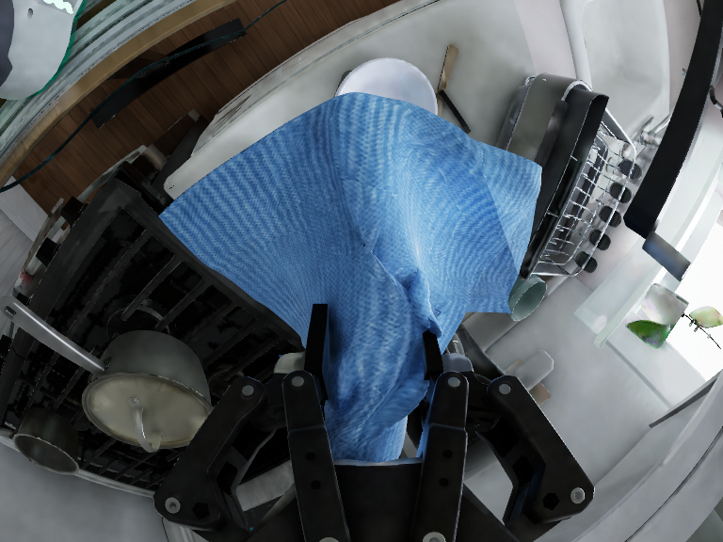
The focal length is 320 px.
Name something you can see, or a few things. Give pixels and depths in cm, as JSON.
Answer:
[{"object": "metal cookware", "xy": [168, 414], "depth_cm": 33.0}, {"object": "dish rack", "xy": [567, 106], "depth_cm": 31.5}, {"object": "grate", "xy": [106, 205], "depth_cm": 26.4}, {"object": "green cup", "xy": [528, 301], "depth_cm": 54.6}, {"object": "empty silver pot", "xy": [55, 436], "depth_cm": 32.2}, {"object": "blue fabric", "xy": [336, 171], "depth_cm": 11.7}]

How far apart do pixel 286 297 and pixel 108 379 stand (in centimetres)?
28.6

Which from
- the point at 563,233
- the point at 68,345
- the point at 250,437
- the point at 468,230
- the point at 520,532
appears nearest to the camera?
the point at 520,532

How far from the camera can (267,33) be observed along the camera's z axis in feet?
3.030

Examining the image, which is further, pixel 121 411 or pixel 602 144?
pixel 602 144

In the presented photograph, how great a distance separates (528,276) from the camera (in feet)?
1.417

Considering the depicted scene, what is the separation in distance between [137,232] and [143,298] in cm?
8.5

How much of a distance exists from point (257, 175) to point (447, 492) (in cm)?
15.7

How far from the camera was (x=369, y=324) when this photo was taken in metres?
0.122

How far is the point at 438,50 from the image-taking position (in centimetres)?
34.3

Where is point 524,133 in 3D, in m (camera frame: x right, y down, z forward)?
(0.229, -0.193, 0.373)

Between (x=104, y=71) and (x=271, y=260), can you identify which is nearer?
(x=271, y=260)

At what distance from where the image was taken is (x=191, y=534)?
1.740ft

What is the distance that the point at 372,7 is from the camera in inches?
38.83

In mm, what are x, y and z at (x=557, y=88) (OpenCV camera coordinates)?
(262, -243, 316)

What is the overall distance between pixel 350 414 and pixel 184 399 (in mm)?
329

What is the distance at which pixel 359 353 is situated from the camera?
12.2 centimetres

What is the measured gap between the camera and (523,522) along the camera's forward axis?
0.216 ft
